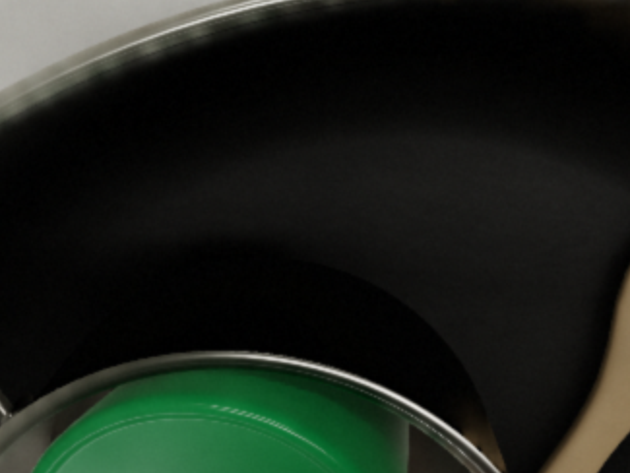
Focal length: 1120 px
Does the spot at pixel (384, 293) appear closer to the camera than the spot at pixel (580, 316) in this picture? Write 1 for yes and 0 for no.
1
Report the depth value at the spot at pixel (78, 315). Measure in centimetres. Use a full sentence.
The distance between the camera and the spot at pixel (78, 315) comes out to 22.9 centimeters.
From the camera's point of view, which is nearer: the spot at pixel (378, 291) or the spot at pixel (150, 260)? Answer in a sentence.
Looking at the spot at pixel (378, 291) and the spot at pixel (150, 260), the camera sits closer to the spot at pixel (378, 291).
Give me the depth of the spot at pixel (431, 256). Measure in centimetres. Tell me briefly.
The spot at pixel (431, 256) sits 22.9 centimeters from the camera.
